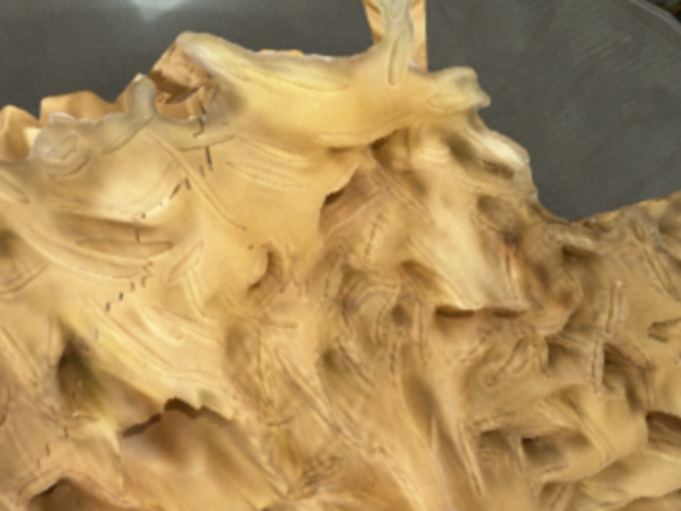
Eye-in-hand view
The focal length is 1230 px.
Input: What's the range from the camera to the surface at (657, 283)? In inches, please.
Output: approx. 6.6 in
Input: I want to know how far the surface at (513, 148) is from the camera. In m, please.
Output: approx. 0.162 m
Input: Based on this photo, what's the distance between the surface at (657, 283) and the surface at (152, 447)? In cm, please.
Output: approx. 7.2 cm
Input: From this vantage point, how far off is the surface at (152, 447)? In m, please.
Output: approx. 0.165 m
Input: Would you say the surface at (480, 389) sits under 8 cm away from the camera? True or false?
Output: false
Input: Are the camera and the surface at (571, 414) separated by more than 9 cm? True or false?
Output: true
